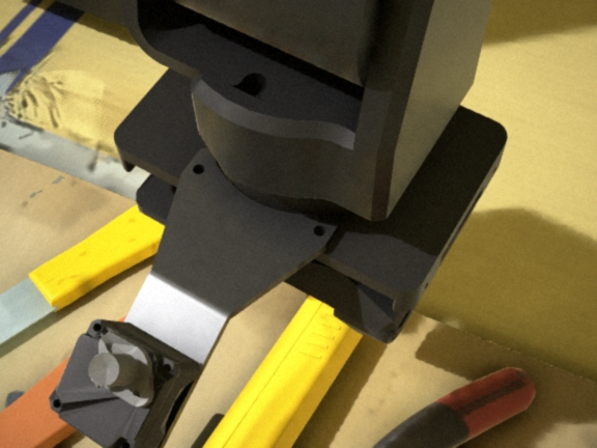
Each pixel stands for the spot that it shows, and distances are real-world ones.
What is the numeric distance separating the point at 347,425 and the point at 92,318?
115 mm

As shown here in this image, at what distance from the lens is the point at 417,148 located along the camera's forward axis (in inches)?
8.80

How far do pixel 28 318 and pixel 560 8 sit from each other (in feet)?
1.10

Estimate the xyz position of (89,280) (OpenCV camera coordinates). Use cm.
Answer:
(-8.7, 2.4, 37.9)

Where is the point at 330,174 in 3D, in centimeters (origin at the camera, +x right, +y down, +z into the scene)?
(0.8, -1.2, 22.0)

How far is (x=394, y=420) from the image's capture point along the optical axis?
0.35m

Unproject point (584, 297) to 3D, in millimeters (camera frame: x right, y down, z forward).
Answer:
(127, 32, 400)

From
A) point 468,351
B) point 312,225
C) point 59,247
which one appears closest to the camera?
point 312,225

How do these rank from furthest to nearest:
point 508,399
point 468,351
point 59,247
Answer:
point 59,247 → point 468,351 → point 508,399

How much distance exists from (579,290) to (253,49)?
0.785 ft

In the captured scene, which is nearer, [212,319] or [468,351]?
[212,319]

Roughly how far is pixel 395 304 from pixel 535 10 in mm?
316

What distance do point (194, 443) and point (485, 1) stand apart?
20.1cm

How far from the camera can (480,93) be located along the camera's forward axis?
1.544 ft

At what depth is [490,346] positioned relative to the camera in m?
0.37

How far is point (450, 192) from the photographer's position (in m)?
0.26

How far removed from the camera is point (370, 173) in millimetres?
210

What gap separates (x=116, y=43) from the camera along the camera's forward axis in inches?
19.19

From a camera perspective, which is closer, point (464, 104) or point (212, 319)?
point (212, 319)

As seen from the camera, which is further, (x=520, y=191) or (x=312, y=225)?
(x=520, y=191)

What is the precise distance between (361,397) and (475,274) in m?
0.09

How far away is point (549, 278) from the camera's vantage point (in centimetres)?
40.6

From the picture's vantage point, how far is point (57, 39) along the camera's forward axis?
488 millimetres
